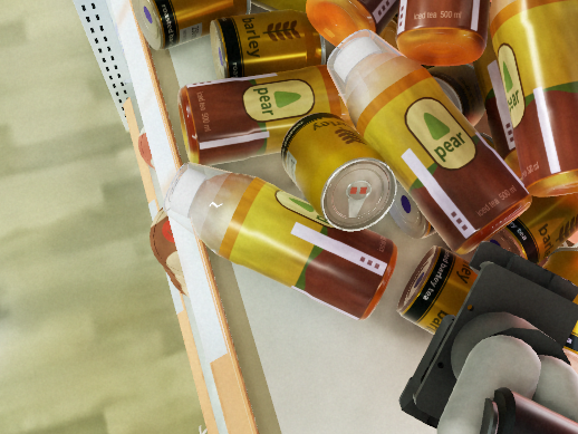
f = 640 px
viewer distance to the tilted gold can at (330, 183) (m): 0.467
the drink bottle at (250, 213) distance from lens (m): 0.490
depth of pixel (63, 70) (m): 1.666
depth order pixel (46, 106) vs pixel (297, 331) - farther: pixel (46, 106)
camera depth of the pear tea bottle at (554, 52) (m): 0.426
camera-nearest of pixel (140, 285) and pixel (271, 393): pixel (271, 393)
